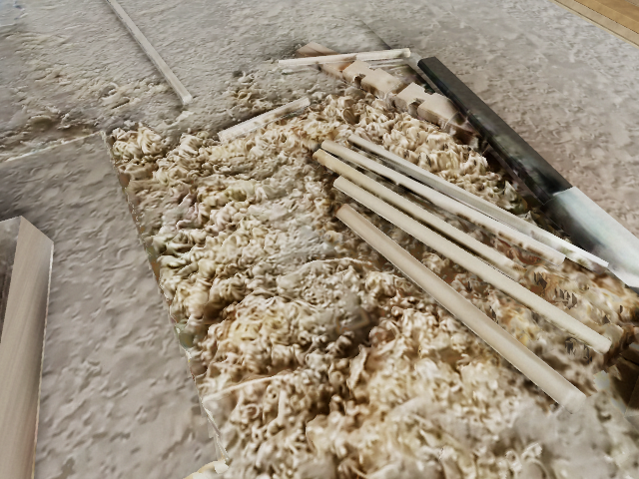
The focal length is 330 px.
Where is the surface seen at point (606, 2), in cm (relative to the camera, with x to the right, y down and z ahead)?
(101.7, -84.2, 119.0)

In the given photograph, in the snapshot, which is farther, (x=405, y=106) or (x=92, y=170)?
(x=405, y=106)

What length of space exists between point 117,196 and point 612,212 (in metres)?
0.389

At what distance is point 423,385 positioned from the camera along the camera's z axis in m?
0.181

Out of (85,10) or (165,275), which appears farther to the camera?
(85,10)

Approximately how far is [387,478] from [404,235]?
0.146 m

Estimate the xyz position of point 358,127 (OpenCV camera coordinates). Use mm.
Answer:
(35, -101, 296)

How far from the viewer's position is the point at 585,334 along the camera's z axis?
18.9 centimetres

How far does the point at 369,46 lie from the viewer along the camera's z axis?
15.56 inches

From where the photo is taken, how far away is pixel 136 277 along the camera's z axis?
8.74 inches

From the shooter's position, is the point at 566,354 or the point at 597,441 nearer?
the point at 597,441

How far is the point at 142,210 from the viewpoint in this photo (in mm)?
254

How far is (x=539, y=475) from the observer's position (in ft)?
0.539

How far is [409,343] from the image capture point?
0.633 feet

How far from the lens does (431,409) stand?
17.9cm

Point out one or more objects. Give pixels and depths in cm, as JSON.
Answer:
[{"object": "wooden stick", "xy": [529, 242], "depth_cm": 22.1}]

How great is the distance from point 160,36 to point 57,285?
346 millimetres

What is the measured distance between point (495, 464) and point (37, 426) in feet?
0.782
